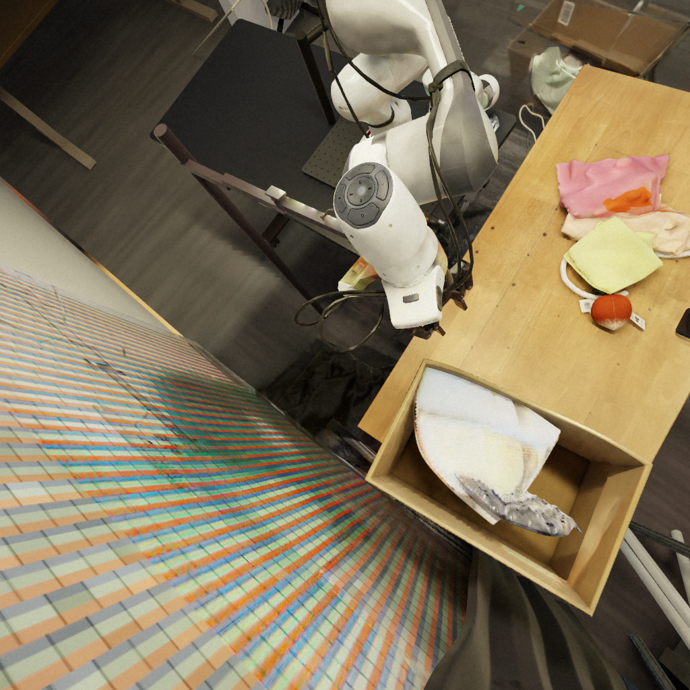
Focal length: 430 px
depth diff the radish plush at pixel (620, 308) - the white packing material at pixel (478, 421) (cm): 20
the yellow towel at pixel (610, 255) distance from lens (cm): 101
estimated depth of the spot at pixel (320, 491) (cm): 126
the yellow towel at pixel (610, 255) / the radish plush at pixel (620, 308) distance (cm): 14
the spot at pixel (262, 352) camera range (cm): 222
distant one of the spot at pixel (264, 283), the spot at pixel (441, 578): spot at pixel (264, 283)
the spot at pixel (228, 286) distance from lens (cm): 237
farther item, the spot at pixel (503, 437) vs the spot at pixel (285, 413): spot at pixel (285, 413)
